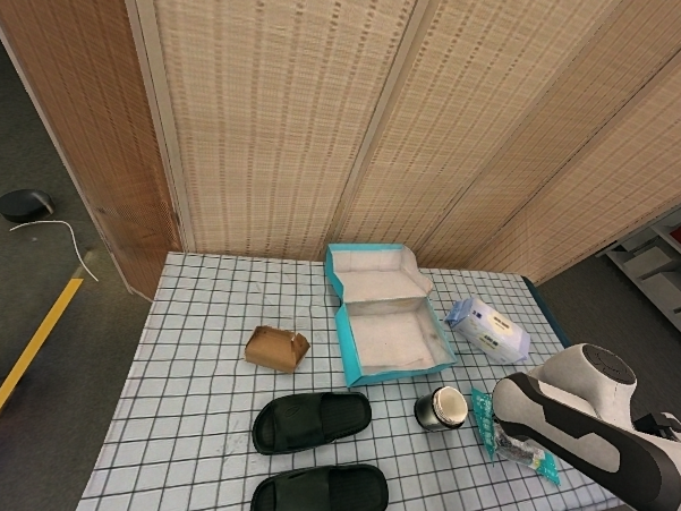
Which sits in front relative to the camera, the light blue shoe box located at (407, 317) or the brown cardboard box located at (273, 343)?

the brown cardboard box

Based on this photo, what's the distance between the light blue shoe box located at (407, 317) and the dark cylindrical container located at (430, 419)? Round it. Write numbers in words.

twenty-nine centimetres

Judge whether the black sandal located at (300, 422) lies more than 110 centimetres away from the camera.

no

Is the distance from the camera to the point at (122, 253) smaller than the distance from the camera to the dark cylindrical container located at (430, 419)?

no

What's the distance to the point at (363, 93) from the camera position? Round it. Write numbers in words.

fifty-nine centimetres

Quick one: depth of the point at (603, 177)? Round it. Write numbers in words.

one hundred eleven centimetres

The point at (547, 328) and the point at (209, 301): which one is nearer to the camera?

the point at (209, 301)

